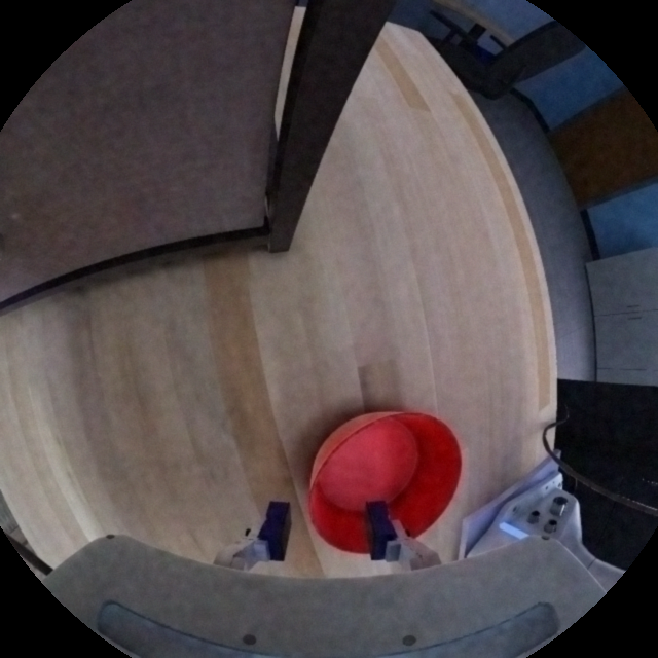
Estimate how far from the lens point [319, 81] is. 4.6 cm or so.
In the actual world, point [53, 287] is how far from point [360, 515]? Roughly 29.9 cm.
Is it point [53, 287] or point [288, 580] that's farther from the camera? I'd go with point [53, 287].
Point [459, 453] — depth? Roughly 16.6 cm.
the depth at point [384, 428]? I'd estimate 19.8 cm.
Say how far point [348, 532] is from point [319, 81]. Close to 25.0 cm.
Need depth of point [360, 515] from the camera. 18.6 cm.
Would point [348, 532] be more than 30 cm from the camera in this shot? No
